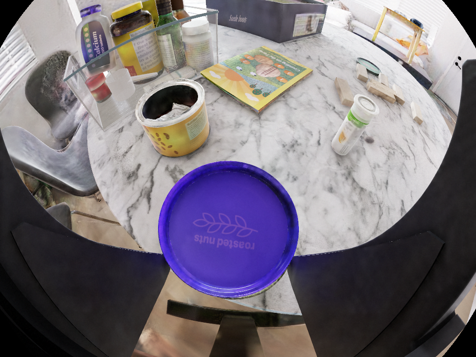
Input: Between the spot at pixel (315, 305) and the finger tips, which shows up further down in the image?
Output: the spot at pixel (315, 305)
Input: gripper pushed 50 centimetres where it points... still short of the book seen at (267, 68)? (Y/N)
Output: N
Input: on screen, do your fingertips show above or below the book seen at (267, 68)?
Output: below
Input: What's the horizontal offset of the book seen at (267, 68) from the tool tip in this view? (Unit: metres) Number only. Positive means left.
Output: -0.063
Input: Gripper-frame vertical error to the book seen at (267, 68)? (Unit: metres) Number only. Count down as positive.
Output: -0.186
